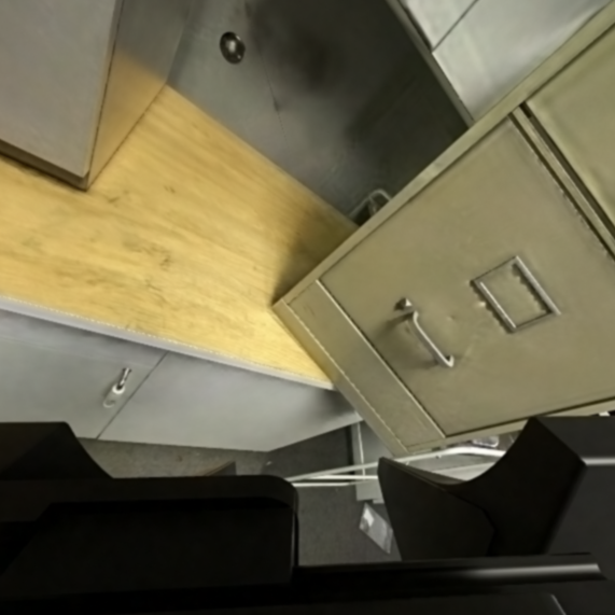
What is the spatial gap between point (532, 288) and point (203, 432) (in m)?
0.930

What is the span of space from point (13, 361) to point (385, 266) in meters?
0.602

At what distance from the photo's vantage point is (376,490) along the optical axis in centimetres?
142.4

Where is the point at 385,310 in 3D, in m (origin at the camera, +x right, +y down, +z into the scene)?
(0.126, 0.002, 0.415)

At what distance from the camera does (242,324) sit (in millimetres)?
473

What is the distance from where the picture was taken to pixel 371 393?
0.497 metres

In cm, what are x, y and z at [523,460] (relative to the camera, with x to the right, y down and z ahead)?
(4.3, 3.0, 5.1)

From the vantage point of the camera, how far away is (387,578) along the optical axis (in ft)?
0.110

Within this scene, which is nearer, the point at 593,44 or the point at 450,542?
the point at 450,542

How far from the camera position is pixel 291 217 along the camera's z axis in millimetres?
737

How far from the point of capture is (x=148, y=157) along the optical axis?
52.6cm

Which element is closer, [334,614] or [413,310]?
[334,614]

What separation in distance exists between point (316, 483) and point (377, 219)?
142.2 cm

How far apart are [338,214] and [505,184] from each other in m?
0.697

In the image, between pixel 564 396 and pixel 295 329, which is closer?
pixel 564 396

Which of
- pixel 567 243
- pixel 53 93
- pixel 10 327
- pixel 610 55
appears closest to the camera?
pixel 610 55

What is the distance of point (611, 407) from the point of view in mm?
312

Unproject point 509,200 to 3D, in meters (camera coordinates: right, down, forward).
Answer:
(0.227, -0.120, 0.280)

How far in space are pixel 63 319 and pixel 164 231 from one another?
7.64 inches

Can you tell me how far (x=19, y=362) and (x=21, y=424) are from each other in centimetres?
60.0

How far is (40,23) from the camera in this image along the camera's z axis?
0.258 metres

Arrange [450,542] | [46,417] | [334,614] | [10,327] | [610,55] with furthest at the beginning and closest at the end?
1. [46,417]
2. [10,327]
3. [610,55]
4. [450,542]
5. [334,614]

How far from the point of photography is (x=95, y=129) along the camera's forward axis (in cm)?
34.1
